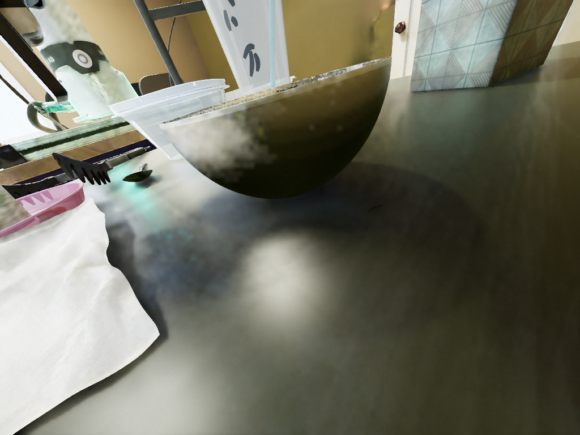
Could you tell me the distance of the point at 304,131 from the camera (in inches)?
2.53

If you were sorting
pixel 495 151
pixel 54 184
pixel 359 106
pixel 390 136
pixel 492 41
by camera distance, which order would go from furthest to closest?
1. pixel 54 184
2. pixel 492 41
3. pixel 390 136
4. pixel 495 151
5. pixel 359 106

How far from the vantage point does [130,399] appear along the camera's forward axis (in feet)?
0.179

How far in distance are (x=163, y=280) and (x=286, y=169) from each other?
0.267ft

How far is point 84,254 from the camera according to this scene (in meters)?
0.105

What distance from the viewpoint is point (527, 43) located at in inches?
8.51

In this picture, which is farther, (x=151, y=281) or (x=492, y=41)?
(x=492, y=41)

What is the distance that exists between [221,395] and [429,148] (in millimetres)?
179

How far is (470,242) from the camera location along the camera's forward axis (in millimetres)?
69

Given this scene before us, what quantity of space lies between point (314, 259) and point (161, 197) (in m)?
0.181

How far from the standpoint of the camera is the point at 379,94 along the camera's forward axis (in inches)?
2.90

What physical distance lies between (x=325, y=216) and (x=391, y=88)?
44.4 centimetres

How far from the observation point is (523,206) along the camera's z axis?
76mm

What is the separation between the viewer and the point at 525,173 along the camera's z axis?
0.092m

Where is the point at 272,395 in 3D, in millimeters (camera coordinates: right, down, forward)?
(-5, 47, 48)

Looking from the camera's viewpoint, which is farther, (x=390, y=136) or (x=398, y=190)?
(x=390, y=136)

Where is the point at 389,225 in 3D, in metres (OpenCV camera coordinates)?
(0.046, 0.004, 0.085)
